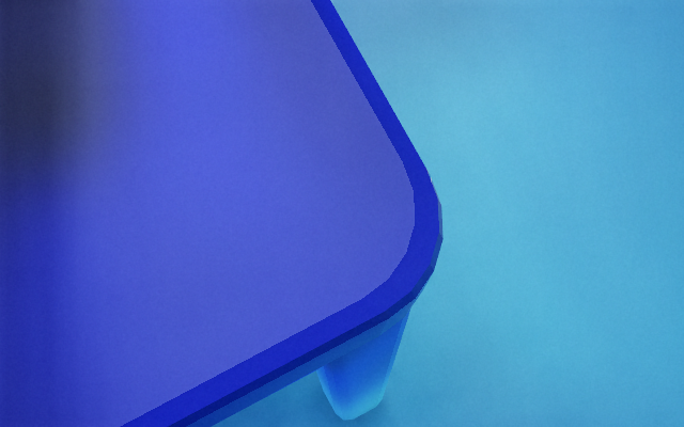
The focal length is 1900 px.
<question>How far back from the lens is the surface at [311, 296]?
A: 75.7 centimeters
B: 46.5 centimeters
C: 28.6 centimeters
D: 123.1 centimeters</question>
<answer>A</answer>
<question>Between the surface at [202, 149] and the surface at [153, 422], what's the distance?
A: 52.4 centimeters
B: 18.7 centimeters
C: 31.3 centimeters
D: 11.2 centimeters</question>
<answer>D</answer>
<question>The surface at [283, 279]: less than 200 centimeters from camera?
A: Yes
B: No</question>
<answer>A</answer>
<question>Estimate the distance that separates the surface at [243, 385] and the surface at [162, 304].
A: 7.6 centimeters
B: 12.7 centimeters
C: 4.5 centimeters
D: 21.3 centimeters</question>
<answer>C</answer>
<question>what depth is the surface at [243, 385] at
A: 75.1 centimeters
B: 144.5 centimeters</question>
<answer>A</answer>
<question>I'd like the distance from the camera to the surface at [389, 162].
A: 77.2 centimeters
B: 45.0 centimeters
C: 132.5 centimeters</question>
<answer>A</answer>
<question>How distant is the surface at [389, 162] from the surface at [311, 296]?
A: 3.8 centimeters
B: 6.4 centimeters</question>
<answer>B</answer>
